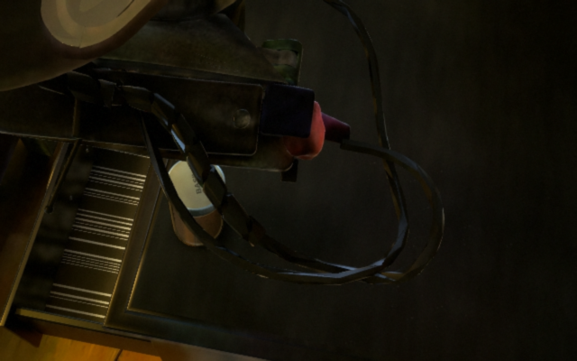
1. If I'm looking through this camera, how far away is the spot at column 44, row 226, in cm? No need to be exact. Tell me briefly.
Depth: 104 centimeters.
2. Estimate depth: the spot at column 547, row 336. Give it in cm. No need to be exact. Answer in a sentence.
Its depth is about 55 centimeters.
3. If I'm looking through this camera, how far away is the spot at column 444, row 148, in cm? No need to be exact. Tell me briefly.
Looks like 62 centimeters.
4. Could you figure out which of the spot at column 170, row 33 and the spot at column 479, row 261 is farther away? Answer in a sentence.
The farther one is the spot at column 479, row 261.
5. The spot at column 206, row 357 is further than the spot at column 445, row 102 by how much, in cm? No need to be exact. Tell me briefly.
About 11 centimeters.
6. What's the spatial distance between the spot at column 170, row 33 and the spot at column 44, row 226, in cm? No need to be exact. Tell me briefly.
~86 centimeters
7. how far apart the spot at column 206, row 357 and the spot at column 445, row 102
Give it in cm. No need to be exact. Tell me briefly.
Around 39 centimeters.
